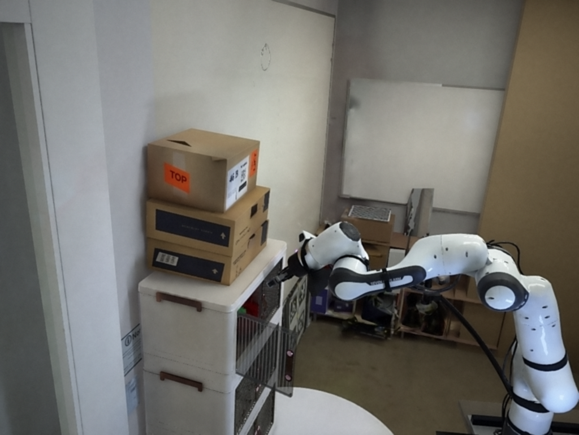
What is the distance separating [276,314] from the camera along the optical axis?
1.702 metres

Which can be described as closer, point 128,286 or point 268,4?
point 128,286

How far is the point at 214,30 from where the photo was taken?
5.358ft

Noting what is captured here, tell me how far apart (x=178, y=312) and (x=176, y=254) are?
0.168 metres

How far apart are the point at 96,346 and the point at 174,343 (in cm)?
36.1

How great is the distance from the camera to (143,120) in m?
1.308

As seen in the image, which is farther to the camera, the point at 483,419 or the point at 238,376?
the point at 483,419

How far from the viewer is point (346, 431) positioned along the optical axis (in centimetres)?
195.6

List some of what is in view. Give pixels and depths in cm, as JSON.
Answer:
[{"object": "brown cardboard box", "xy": [229, 268], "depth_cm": 133.8}]

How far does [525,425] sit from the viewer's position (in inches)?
53.79

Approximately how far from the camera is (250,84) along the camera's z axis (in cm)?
201.6

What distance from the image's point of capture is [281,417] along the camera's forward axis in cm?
200.9

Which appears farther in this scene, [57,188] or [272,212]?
[272,212]

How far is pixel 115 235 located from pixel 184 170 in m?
0.251

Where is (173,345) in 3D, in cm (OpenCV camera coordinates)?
(-33.0, 36.5, 136.5)

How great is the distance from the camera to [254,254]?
1.522 m

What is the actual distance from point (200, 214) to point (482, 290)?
76.1cm

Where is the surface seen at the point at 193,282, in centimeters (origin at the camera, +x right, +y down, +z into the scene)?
(-27.6, 18.5, 136.8)
